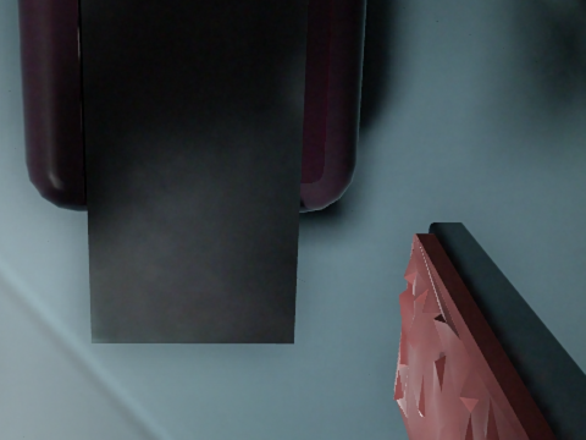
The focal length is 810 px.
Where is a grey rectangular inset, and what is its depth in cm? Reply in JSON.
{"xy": [206, 141], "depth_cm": 10.7}
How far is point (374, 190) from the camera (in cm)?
12.9
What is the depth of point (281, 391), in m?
0.14
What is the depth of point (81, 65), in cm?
10.6
